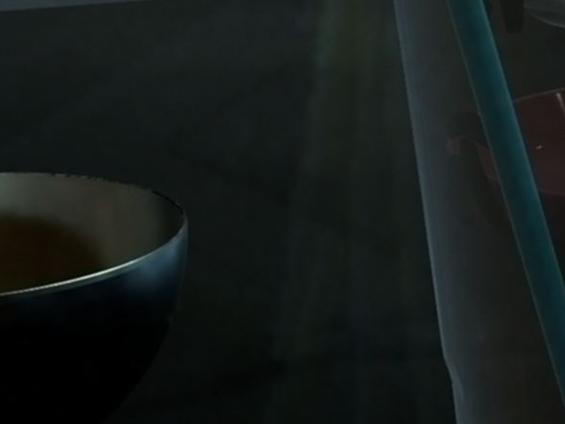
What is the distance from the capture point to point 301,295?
90.1 centimetres

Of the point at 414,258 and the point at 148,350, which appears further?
the point at 414,258

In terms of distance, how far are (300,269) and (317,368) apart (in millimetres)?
101

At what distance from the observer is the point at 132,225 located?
0.790m

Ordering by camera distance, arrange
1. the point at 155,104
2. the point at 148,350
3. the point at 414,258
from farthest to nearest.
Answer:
the point at 155,104
the point at 414,258
the point at 148,350

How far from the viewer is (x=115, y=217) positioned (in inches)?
31.29

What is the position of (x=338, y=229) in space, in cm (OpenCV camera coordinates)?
(1.8, 0.6, 97.2)

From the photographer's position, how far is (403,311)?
0.879m

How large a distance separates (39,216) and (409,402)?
0.109 meters

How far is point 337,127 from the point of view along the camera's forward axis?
111.2 centimetres

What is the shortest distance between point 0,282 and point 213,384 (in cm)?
6.4

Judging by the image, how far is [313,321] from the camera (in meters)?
0.875

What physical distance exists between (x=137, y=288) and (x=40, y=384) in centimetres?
3.2

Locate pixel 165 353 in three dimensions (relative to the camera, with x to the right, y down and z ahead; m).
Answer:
(-0.033, 0.039, 0.852)

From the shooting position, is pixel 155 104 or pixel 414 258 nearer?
pixel 414 258

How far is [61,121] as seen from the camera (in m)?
1.145

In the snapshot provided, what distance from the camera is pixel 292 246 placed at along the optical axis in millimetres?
955
